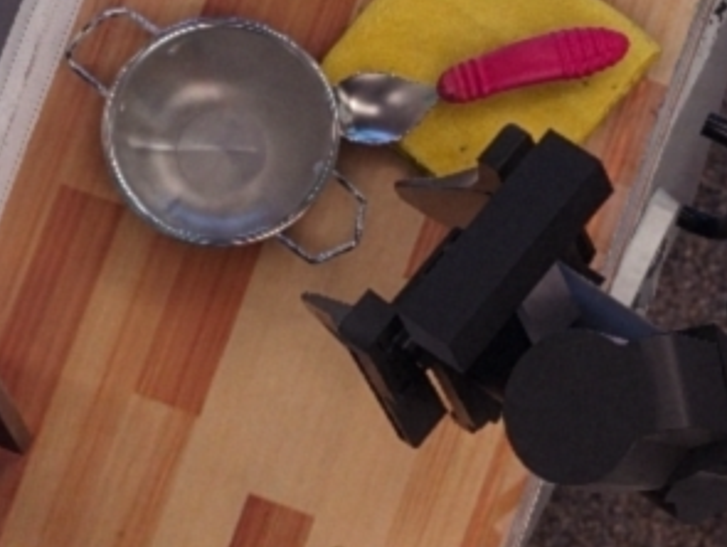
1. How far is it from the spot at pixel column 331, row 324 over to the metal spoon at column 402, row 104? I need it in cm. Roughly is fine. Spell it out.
fourteen centimetres
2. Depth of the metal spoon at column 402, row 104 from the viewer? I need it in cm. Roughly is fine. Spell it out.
two hundred eighteen centimetres
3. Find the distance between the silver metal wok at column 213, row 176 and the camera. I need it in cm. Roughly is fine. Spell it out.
two hundred eighteen centimetres
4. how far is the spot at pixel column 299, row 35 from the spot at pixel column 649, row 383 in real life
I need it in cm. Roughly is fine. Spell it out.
thirty-six centimetres
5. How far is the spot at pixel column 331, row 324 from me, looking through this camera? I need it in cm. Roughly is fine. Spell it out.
two hundred eight centimetres
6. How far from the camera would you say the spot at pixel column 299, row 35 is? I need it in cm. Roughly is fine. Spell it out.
two hundred twenty centimetres
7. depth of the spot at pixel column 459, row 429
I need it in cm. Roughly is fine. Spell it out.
two hundred sixteen centimetres
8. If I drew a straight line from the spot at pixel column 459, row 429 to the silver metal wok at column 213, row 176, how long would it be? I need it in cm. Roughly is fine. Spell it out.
fifteen centimetres
